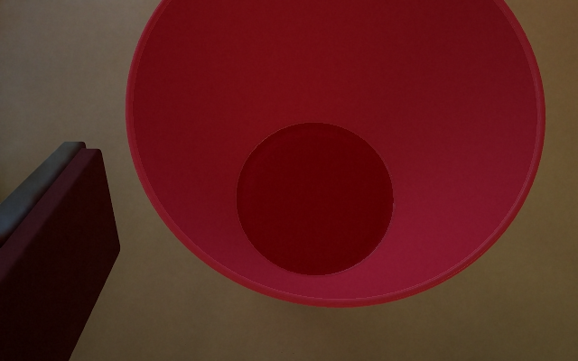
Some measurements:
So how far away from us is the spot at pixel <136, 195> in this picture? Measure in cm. ~17.3 cm
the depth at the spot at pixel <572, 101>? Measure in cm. ~18.1 cm
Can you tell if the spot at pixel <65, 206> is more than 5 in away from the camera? No
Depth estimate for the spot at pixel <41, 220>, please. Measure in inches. ~2.6 in
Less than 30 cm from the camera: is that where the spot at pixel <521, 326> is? Yes
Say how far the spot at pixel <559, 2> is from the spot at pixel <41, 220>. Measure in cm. ~19.7 cm
